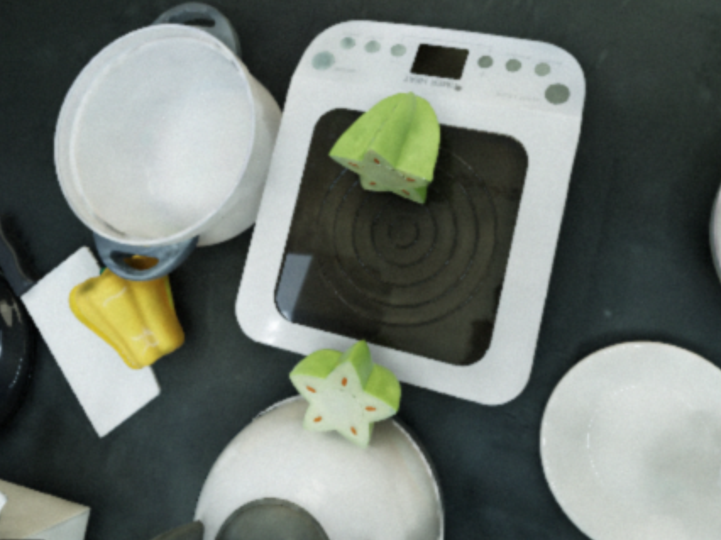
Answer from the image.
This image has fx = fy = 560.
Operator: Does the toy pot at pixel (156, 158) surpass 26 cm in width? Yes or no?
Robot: No.
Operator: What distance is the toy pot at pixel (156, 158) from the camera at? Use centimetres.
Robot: 35
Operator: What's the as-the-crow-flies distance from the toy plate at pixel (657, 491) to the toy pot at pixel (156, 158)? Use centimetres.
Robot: 33
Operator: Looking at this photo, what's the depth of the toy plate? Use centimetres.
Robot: 27
